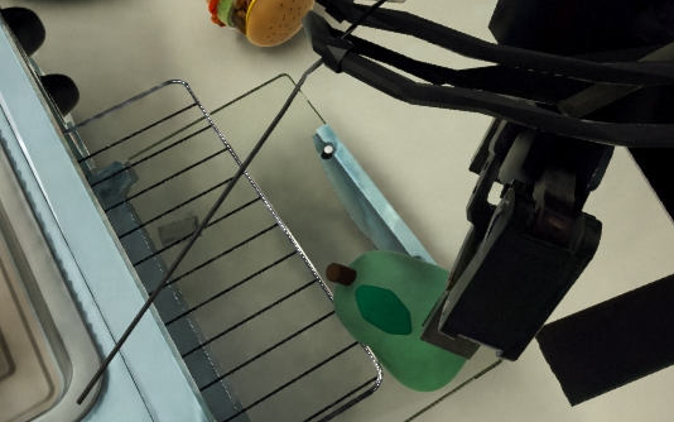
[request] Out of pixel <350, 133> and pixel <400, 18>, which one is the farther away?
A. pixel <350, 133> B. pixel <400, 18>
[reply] A.
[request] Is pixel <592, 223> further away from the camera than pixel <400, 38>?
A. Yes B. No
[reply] B.
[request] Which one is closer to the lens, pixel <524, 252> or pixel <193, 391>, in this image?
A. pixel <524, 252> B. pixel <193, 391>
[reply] A.
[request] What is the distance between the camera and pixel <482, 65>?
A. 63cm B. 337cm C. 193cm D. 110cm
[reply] A.
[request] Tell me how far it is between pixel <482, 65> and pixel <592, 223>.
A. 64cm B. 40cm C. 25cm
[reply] B.
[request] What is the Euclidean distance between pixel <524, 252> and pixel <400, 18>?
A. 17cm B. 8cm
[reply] B.
